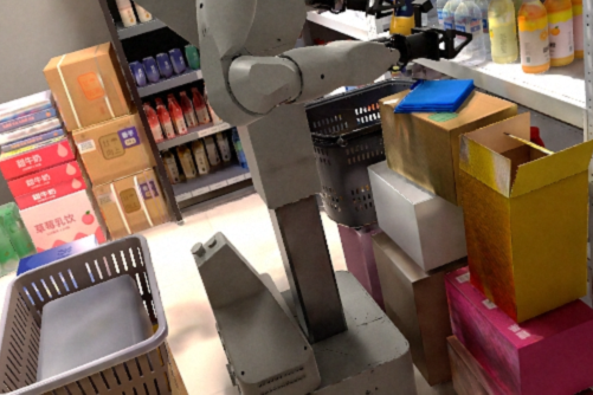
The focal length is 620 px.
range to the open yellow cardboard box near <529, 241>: 4.6 ft
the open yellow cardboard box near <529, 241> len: 1.6 ft
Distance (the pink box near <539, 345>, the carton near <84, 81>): 8.0 ft
